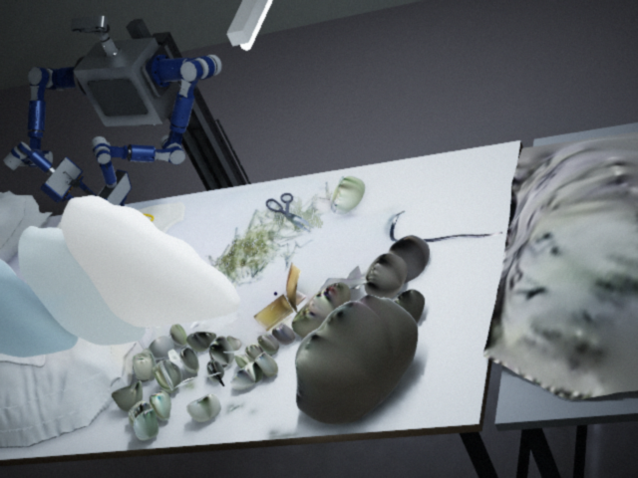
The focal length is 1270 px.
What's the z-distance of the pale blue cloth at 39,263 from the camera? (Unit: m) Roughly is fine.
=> 3.4 m
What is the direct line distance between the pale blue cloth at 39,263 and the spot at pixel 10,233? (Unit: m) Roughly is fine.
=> 1.7 m
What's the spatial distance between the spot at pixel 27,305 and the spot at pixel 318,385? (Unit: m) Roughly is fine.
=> 0.9 m
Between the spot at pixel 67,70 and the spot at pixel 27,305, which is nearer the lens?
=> The spot at pixel 27,305
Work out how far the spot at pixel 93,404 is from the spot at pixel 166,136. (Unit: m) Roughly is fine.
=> 1.1 m
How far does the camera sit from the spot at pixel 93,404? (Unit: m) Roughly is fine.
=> 4.1 m
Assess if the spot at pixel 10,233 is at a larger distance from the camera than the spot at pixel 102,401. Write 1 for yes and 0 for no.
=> 1
